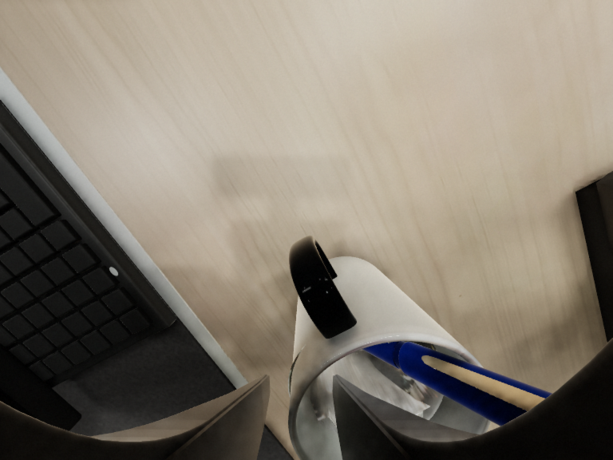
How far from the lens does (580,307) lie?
0.170 m

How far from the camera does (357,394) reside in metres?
0.059

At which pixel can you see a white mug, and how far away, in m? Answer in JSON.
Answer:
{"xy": [350, 296], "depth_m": 0.091}

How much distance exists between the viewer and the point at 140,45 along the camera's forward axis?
0.117 meters

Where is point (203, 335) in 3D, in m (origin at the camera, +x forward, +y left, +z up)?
(0.162, 0.091, -0.094)

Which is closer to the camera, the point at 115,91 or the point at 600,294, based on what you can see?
the point at 115,91

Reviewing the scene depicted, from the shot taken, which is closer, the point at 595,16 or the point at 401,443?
the point at 401,443

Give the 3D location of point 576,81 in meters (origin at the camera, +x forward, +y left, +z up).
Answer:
(0.129, -0.193, 0.106)

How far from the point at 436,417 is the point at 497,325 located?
0.141 meters

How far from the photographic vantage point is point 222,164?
133 millimetres

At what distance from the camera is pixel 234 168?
134mm

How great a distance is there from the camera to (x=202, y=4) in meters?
0.113

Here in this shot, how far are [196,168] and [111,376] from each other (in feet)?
0.667

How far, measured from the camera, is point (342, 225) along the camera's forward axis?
0.479ft

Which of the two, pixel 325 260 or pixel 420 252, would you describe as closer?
pixel 325 260

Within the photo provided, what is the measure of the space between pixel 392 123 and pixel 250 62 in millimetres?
106

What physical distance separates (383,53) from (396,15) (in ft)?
0.073

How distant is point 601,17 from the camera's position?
0.399ft
